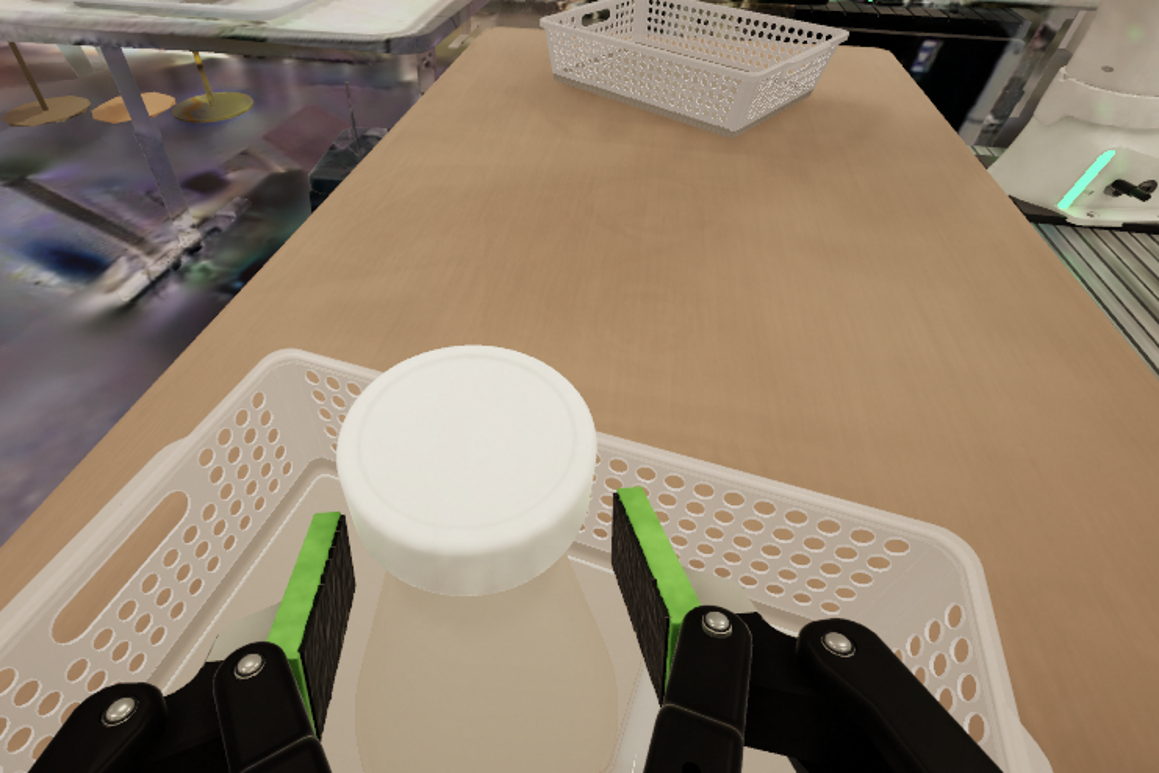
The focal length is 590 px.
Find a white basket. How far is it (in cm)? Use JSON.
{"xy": [745, 105], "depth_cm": 60.8}
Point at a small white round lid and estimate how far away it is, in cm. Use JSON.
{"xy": [454, 427], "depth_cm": 12.5}
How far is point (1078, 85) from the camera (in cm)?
68.0
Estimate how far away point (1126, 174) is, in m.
0.69
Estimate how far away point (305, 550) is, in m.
0.13
